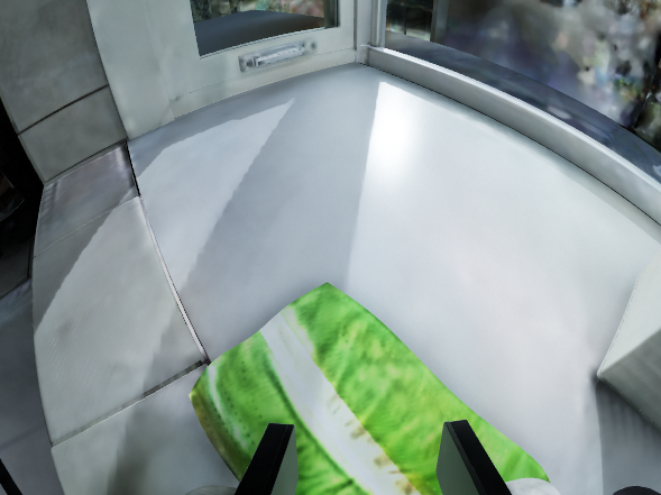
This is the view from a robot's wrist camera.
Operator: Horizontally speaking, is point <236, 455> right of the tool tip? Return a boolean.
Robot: false
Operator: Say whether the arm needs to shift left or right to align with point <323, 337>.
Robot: left
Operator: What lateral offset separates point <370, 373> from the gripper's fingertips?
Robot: right 0.4 centimetres
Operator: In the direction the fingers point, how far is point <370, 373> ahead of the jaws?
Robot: ~3.2 centimetres
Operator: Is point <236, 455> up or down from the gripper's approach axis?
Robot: down
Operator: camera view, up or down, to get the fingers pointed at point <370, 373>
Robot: up
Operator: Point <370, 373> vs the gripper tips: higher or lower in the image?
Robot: higher
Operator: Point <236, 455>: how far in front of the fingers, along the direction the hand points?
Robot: ~1.0 centimetres
